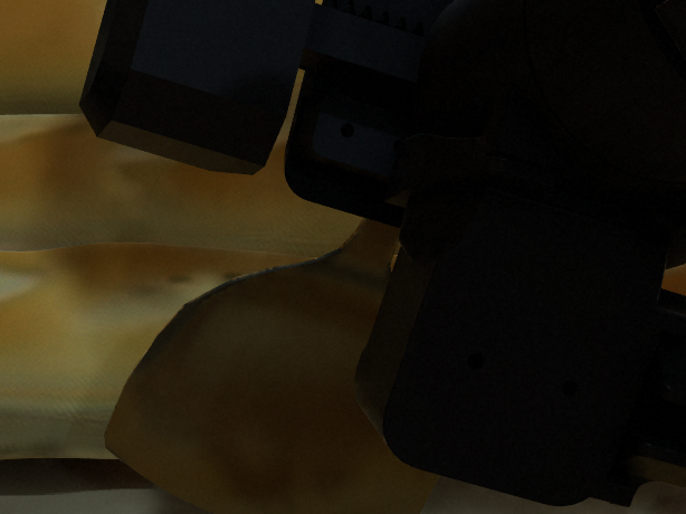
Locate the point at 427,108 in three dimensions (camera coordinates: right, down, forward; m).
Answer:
(0.017, -0.031, 0.421)

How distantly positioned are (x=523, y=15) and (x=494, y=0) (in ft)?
0.064

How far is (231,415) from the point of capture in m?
0.570

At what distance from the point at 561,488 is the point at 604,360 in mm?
27

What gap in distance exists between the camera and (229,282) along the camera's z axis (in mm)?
541

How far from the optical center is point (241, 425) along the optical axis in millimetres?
572

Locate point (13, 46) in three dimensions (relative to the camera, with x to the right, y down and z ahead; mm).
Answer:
(-128, -82, 781)

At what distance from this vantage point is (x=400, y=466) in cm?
58.2

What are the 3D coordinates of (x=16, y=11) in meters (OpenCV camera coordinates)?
(-0.127, -0.096, 0.786)

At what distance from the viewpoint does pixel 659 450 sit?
0.397m

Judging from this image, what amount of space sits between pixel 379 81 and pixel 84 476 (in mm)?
272

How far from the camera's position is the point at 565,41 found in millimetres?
352

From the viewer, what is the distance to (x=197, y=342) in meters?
0.558

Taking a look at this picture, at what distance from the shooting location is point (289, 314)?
0.557m

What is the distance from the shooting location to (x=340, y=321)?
1.835 feet
